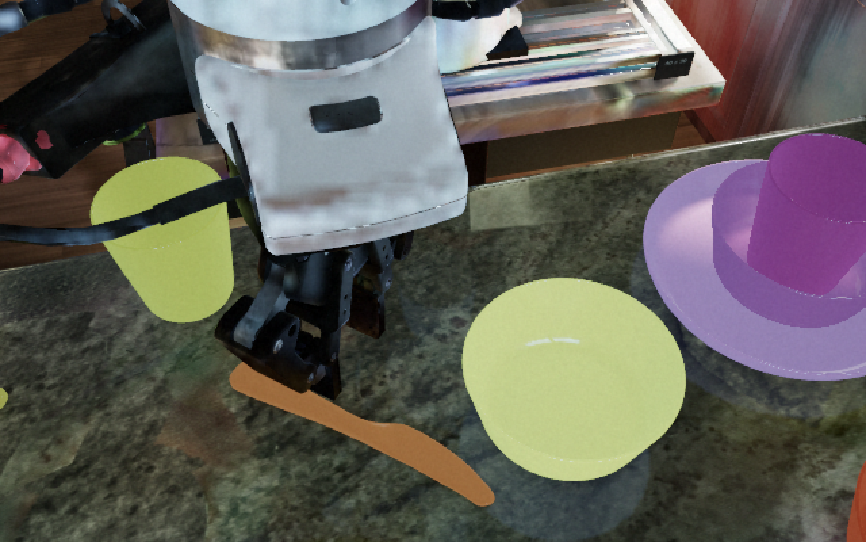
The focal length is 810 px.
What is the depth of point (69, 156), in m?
0.289
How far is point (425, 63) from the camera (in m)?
0.255
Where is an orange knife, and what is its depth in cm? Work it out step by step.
Pixel: (368, 432)
Endpoints: (236, 367), (488, 487)
Size in the image = sqrt((488 - 236)^2 + (487 - 367)^2) = 279 px
True size: about 16.5 cm
Distance from the camera = focal length * true size / size in the image = 810 * 16.5 / 279 = 47.9 cm
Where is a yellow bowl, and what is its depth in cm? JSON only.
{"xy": [558, 399], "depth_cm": 47.7}
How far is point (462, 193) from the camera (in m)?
0.244
